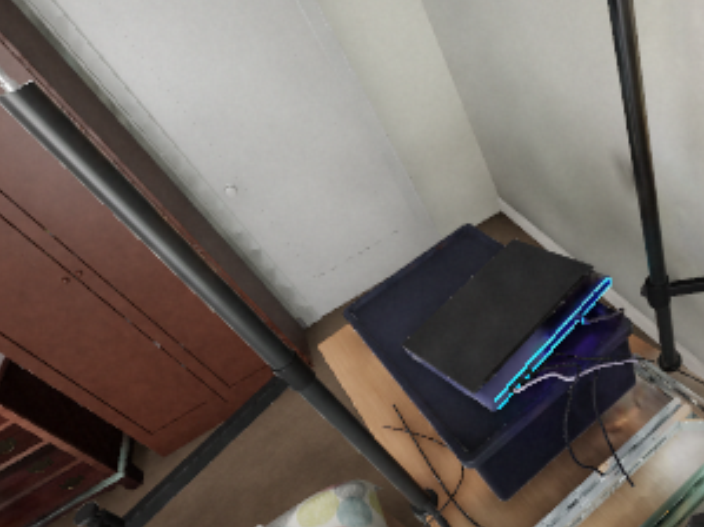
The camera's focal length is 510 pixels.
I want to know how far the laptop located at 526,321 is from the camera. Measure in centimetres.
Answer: It's 91.6 centimetres away.
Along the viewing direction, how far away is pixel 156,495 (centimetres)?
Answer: Looks like 72.9 centimetres.
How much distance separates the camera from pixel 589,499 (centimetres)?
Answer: Roughly 79.0 centimetres.
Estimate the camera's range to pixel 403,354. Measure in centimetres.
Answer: Maybe 108.9 centimetres.
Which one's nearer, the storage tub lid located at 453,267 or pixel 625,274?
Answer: The storage tub lid located at 453,267, it seems.
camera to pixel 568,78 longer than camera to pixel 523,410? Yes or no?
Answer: yes
